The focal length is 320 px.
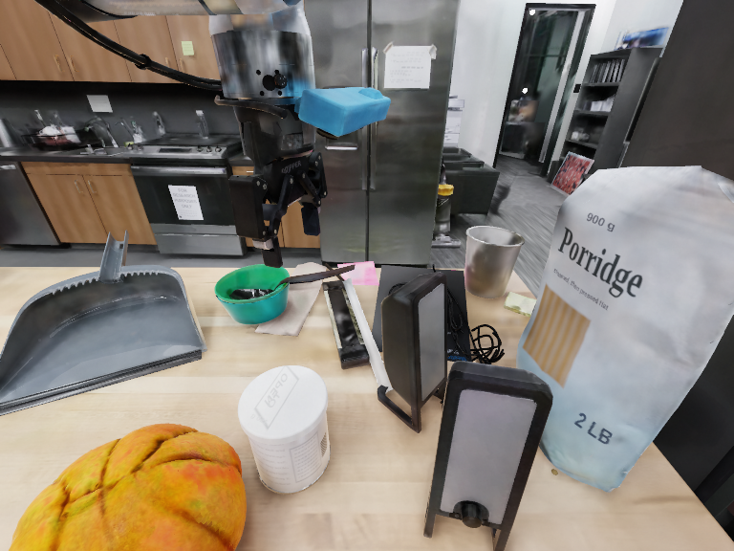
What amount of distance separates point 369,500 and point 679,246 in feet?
1.042

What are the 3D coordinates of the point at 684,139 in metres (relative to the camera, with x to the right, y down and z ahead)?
(0.537, -0.230, 0.539)

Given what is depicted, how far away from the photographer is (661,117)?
1.881 feet

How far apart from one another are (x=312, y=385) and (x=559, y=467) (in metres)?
0.260

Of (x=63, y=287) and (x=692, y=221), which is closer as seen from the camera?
(x=692, y=221)

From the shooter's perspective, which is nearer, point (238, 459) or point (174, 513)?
point (174, 513)

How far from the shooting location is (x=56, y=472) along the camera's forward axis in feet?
1.042

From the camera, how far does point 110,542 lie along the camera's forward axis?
0.609 feet

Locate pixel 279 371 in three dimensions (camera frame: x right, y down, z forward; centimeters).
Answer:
(-8.6, 9.5, 31.4)

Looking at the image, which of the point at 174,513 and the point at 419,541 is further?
the point at 419,541

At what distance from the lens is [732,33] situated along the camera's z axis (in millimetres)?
469

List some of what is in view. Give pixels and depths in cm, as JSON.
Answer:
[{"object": "black speaker", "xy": [415, 376], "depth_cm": 31.9}, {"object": "black utensil", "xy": [326, 274], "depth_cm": 50.9}, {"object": "green bowl", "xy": [254, 315], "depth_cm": 49.8}, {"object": "dark gray dustpan", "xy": [127, 312], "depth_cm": 54.0}, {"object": "silver-grey cup", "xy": [487, 281], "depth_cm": 56.1}]

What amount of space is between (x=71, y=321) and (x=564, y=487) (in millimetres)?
711

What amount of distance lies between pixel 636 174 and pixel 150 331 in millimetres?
618

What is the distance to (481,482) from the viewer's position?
0.757ft

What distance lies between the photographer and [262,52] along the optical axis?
0.259 metres

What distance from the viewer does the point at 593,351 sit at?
0.280 meters

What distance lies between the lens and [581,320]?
28.8 cm
